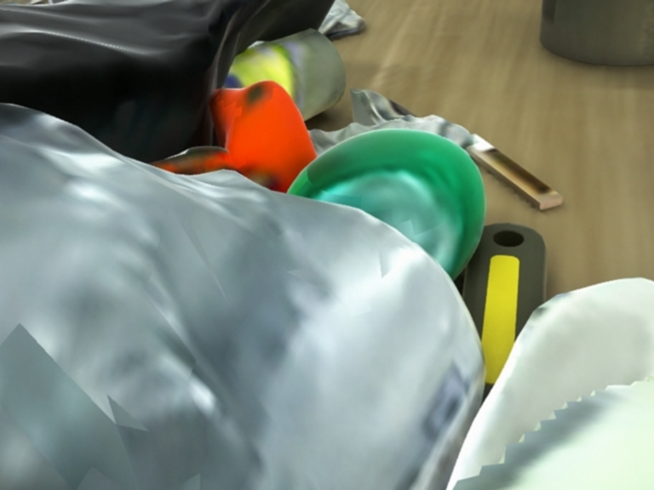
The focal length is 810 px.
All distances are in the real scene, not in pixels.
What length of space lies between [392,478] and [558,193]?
0.560 ft

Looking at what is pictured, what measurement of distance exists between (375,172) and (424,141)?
24 millimetres

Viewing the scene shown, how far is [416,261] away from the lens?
184mm

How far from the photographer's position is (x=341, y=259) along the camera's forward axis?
172mm

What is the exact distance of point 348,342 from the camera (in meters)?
0.17

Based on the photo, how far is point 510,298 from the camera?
0.23 m

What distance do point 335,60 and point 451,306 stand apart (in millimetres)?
199

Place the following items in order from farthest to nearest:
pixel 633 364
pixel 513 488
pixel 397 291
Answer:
1. pixel 633 364
2. pixel 397 291
3. pixel 513 488

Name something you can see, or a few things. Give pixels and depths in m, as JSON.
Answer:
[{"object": "thin rectangular bar", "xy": [513, 172], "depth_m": 0.319}]

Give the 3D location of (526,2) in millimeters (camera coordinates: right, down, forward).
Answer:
(129, -157, 520)

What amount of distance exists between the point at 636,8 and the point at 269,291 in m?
0.32

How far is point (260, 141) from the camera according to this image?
10.46 inches

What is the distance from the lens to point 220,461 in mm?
123

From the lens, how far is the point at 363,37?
480 mm

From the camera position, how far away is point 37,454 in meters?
0.12

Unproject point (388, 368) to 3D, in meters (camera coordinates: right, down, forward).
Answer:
(0.013, 0.026, 0.171)

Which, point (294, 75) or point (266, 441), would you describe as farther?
point (294, 75)
